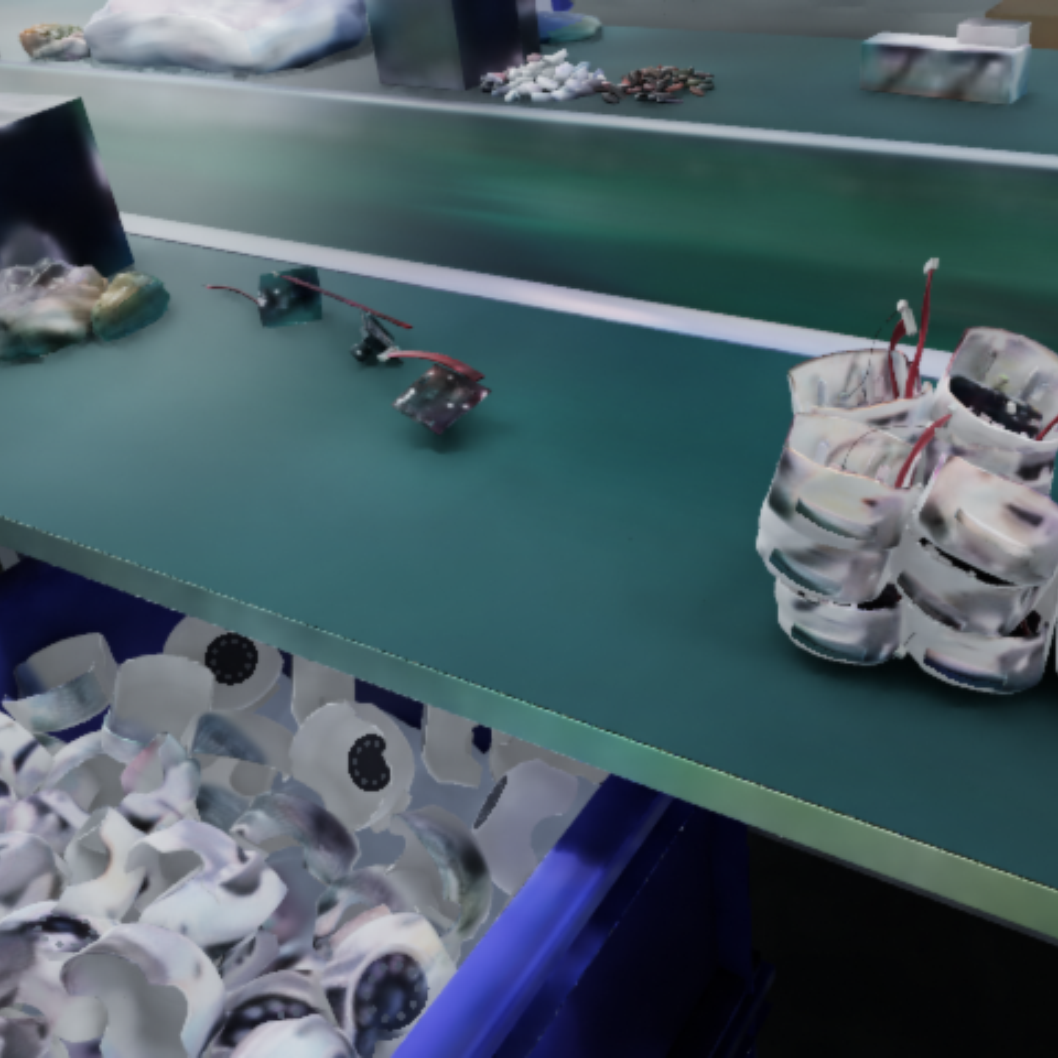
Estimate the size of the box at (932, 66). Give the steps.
True size ≈ 20.1 cm
Opposite edges: (859, 60), (1029, 76)
Apparent size = √((1029 - 859)² + (76 - 60)²) = 171 px
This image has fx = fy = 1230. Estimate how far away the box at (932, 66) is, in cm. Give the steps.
Distance = focal length · true size / apparent size = 1230 · 20.1 / 171 = 144.6 cm
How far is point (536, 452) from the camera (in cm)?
82.1
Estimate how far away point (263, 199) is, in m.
1.309
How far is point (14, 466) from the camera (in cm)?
85.5
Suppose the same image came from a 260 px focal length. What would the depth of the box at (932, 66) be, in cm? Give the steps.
Distance = focal length · true size / apparent size = 260 · 20.1 / 171 = 30.6 cm
